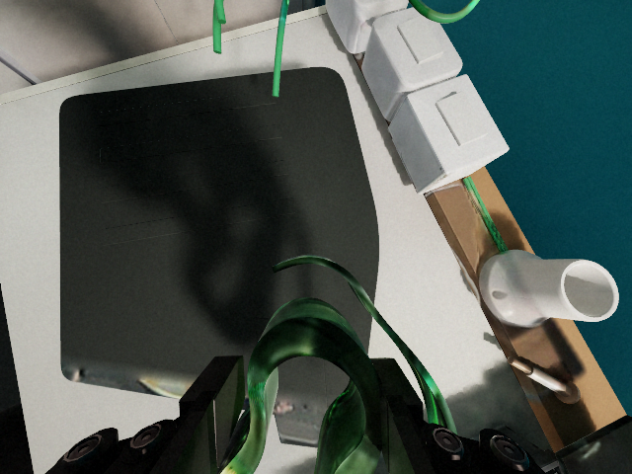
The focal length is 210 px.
Prompt: How far away from the viewer does the green strap at <345, 417> sit?
Response: About 0.064 meters.

Prompt: how far the green strap at <345, 417> from pixel <126, 218>
Response: About 0.172 meters.

Prompt: Is the camera closer to pixel <384, 377> than to pixel <557, 86>? Reply YES or NO.
Response: YES.

Prompt: Estimate the distance that separates pixel <572, 45> and pixel <384, 130>.
Response: About 0.133 meters.

Prompt: Measure how far pixel <602, 55> and pixel <557, 86> are from each other.
Response: About 0.024 meters.

Prompt: Give the 3D distance separating pixel <384, 377> and pixel <253, 460>.
Response: About 0.039 meters.

Prompt: quick q: pixel <384, 130> under 0.3 meters from the cam? Reply YES or NO.
Response: YES.

